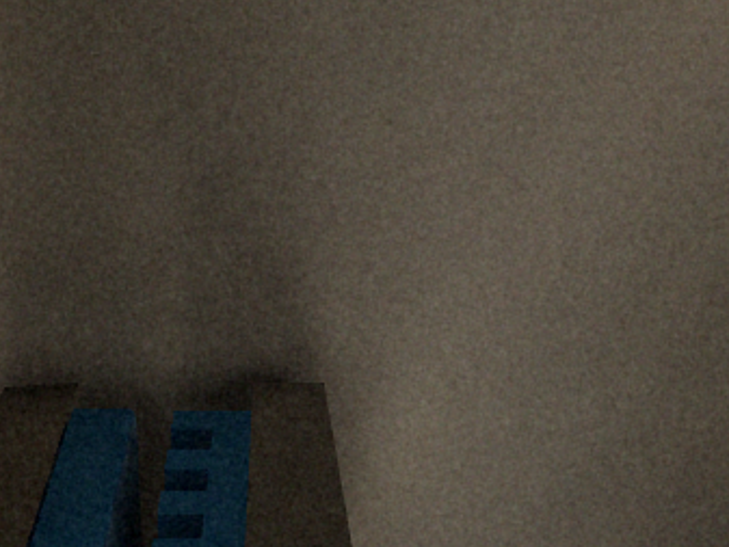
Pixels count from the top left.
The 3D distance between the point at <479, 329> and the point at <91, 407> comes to 20 mm.
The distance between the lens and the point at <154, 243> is 69 mm.
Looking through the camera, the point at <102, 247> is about 68 mm away.
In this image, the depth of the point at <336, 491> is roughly 62 mm.
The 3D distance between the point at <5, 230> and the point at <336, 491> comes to 20 mm.
